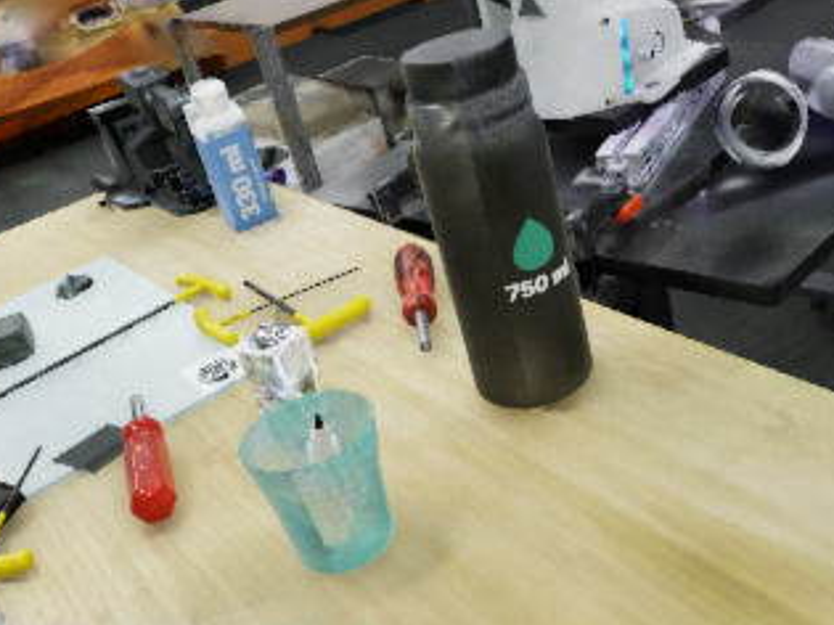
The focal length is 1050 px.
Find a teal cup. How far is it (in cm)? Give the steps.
Location: (334, 538)
Edges: (290, 400), (371, 561)
Apparent size = sqrt((371 - 290)^2 + (561 - 400)^2) = 180 px
Physical size ≈ 10.2 cm
Distance = focal length * physical size / apparent size = 1050 * 10.2 / 180 = 59.5 cm
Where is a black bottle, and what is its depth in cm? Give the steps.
Location: (493, 152)
Edges: (442, 259), (566, 227)
Apparent size = sqrt((566 - 442)^2 + (259 - 227)^2) = 128 px
Physical size ≈ 8.0 cm
Distance = focal length * physical size / apparent size = 1050 * 8.0 / 128 = 65.6 cm
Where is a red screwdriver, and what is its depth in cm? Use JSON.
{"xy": [149, 456], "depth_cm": 68.9}
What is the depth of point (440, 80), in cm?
59.3
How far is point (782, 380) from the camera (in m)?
0.65
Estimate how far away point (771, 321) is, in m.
2.14
